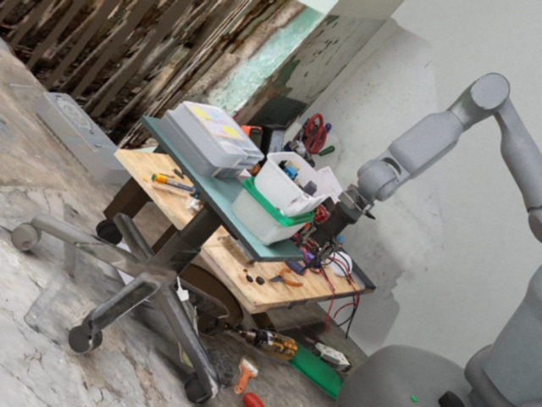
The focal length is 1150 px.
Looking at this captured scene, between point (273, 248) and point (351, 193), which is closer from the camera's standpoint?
point (273, 248)

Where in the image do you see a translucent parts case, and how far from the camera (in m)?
[222, 136], 2.428 m

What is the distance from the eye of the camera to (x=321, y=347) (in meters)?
3.18

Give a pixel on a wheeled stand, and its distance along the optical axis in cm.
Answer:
[147,265], 251.6 cm

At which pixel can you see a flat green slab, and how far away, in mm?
(329, 379), 3093 mm

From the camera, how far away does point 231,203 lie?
2.41 m

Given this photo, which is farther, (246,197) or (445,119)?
(445,119)

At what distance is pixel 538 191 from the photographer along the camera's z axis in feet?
9.12

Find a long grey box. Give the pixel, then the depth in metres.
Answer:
[107,164], 3.076 metres

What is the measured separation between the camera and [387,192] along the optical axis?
2.77 metres

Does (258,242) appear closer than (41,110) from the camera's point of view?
Yes

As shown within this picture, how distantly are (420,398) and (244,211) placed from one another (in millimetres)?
695

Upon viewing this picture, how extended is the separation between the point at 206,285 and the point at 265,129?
1.798ft

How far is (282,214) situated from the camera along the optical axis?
7.610ft

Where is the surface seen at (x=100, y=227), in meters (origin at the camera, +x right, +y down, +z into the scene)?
(-0.412, 0.058, 2.781)

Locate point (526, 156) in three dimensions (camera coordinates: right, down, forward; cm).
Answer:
(62.0, -11.4, 279.5)

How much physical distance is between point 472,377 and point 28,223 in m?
1.15

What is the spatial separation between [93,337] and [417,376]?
86.3cm

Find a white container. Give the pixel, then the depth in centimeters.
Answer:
[268, 230], 234.0 centimeters

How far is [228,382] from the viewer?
2628mm

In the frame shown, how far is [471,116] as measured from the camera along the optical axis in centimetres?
281.3

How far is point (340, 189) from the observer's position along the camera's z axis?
3.41m
